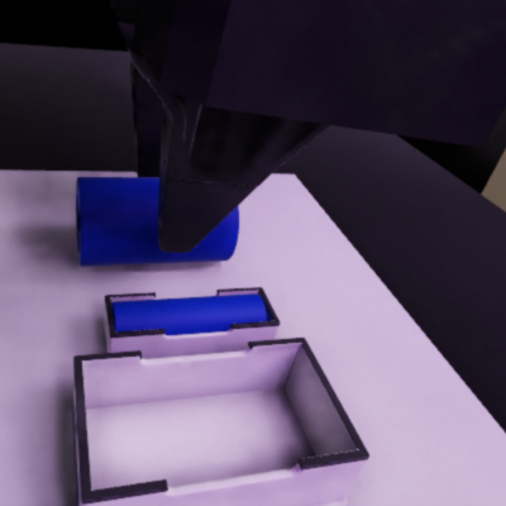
How wide must the gripper open to fit around the thin blue rod?
1.2 centimeters
